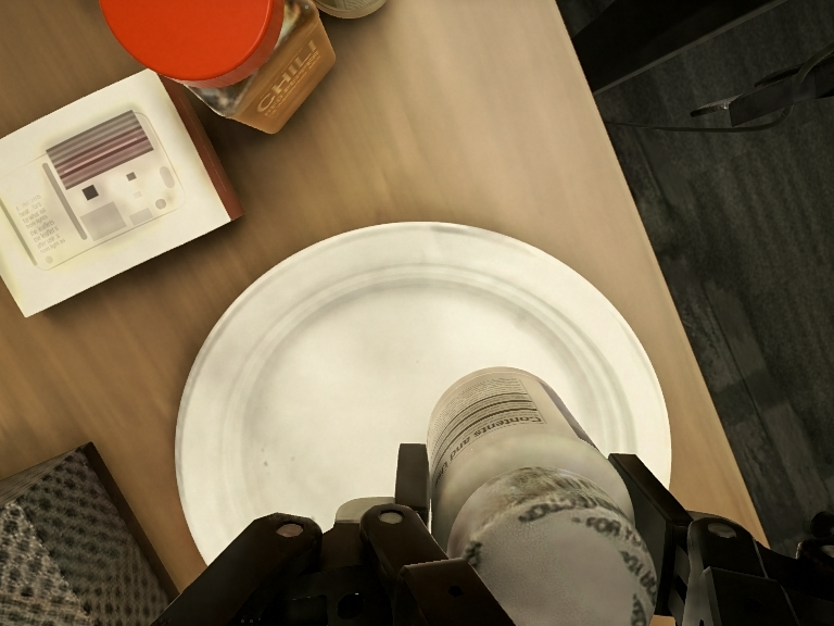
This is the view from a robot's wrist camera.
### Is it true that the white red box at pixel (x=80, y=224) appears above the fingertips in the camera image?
yes

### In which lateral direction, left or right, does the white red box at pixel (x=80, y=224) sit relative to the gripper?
left

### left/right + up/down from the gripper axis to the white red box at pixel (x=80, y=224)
15.5 centimeters left / 6.5 centimeters up

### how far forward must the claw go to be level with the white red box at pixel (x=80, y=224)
approximately 8.8 centimeters

